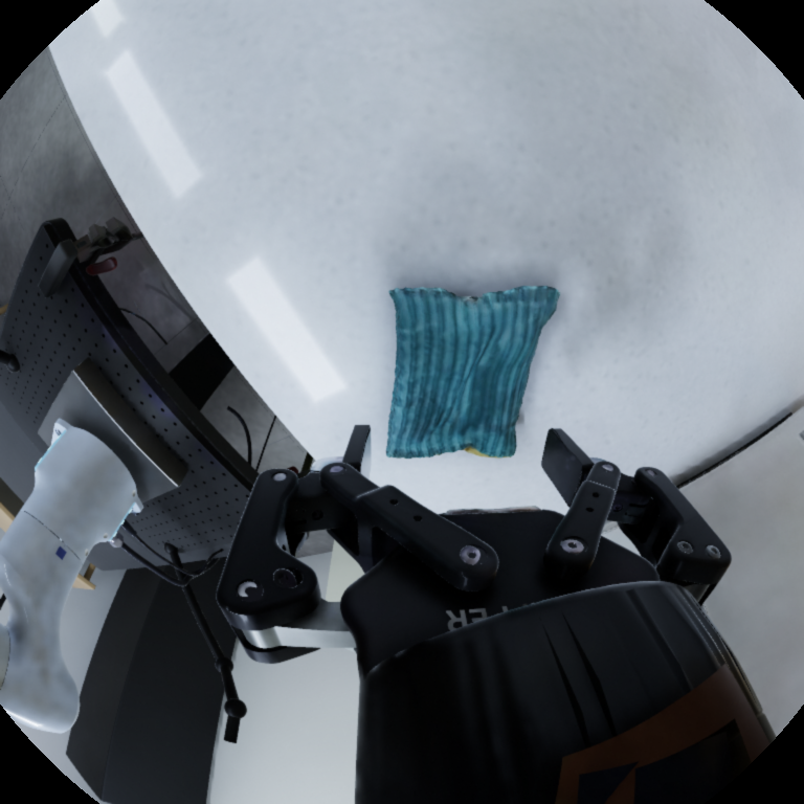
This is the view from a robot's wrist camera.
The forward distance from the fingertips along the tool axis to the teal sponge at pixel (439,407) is 2.0 centimeters.
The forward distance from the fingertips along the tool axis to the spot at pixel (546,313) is 0.5 centimeters.
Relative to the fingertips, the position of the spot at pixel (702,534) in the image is lower.
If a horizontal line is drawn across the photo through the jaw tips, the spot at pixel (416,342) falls above it.
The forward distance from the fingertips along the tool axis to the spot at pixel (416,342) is 0.8 centimeters.
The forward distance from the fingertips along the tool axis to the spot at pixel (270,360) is 3.5 centimeters.
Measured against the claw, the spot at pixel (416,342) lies left.
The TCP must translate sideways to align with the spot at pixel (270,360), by 10.5 centimeters to the left.
